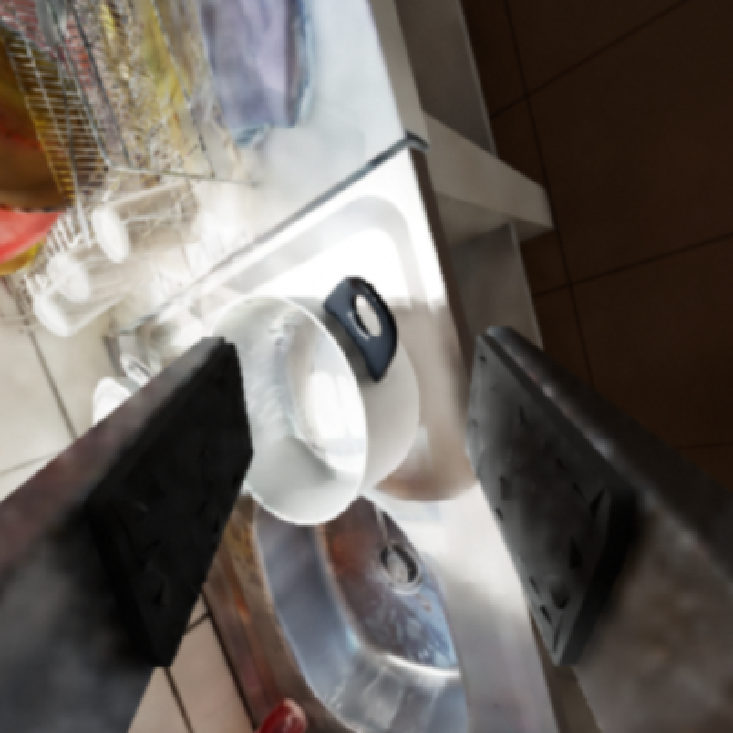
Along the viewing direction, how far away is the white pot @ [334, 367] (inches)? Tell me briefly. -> Estimated at 19.1 inches.
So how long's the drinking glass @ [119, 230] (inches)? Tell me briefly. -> Somewhere around 4.1 inches.
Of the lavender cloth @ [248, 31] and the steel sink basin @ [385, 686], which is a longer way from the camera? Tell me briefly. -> The farther one is the steel sink basin.
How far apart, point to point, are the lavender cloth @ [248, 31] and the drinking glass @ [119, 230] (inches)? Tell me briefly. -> Straight line: 8.9 inches.
